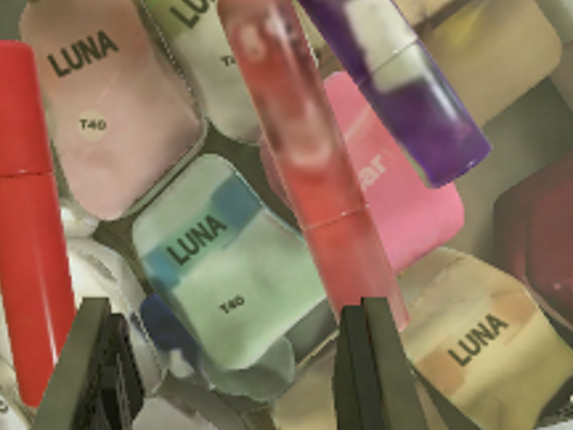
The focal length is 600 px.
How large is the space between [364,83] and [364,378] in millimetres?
80

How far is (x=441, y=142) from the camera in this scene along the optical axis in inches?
5.36

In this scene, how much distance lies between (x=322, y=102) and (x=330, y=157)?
0.013 metres

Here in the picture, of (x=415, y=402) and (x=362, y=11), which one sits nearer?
(x=415, y=402)

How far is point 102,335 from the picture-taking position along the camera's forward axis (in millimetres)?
83

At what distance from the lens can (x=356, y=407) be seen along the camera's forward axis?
74 mm

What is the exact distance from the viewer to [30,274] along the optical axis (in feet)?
0.450

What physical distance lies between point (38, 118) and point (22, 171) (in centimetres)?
1.3

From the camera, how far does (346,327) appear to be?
3.35 inches

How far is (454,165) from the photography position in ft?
0.448

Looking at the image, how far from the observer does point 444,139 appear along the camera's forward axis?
5.35 inches

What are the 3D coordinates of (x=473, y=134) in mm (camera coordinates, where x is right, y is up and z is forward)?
(41, 17, 137)

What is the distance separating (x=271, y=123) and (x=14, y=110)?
0.058 metres

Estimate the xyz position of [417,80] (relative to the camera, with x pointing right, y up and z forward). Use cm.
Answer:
(2.8, 2.8, 13.5)

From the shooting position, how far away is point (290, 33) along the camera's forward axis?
13.6 centimetres

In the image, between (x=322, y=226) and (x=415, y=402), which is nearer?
(x=415, y=402)
